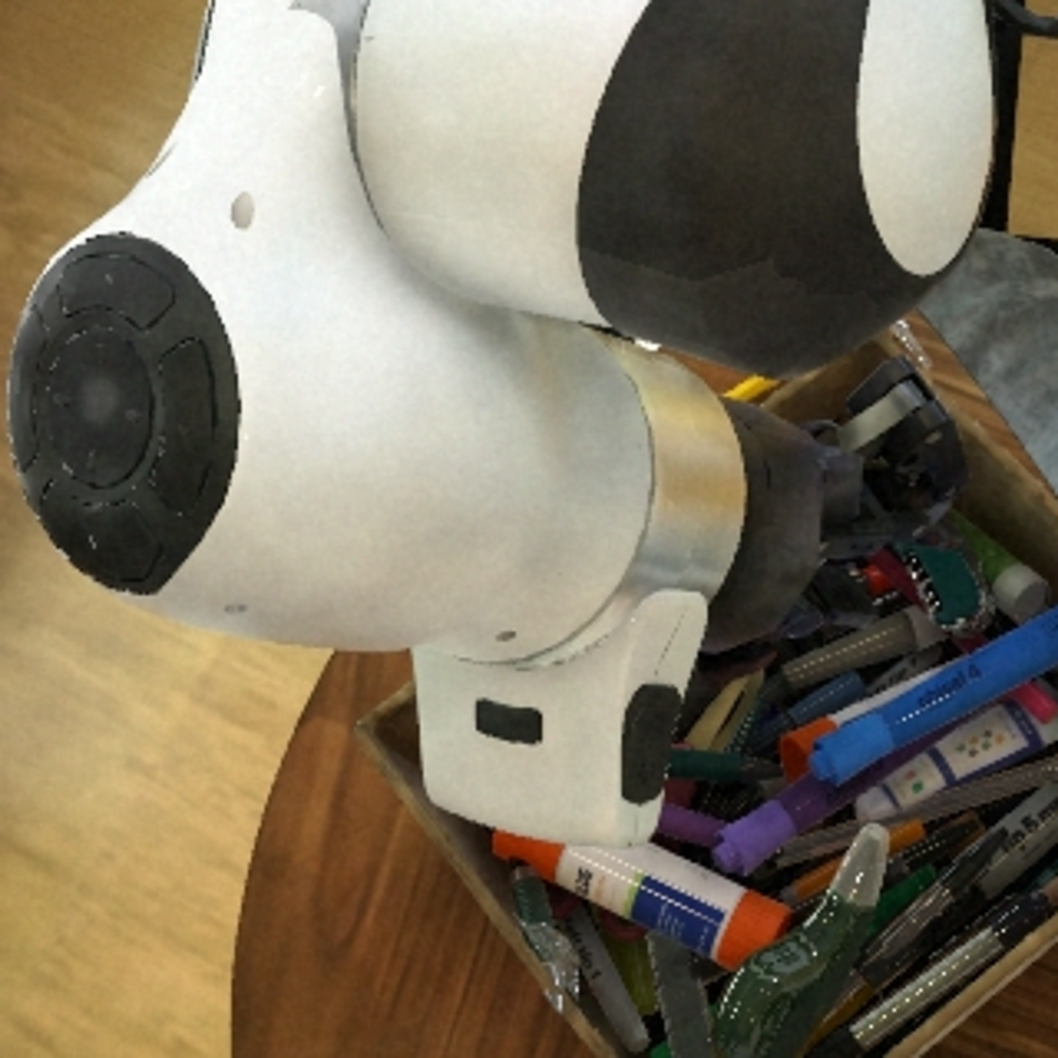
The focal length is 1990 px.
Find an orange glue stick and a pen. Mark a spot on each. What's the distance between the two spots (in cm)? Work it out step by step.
Orange glue stick: at (715, 904), depth: about 66.5 cm
Pen: at (891, 1016), depth: about 66.3 cm
Offset across the image: about 6.9 cm
Depth offset = 66.5 - 66.3 = 0.2 cm
Total distance = sqrt(offset across the image^2 + depth offset^2) = sqrt(6.9^2 + 0.2^2) = 6.9 cm
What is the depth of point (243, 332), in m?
0.374
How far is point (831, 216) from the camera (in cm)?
36.6
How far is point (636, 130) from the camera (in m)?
0.366
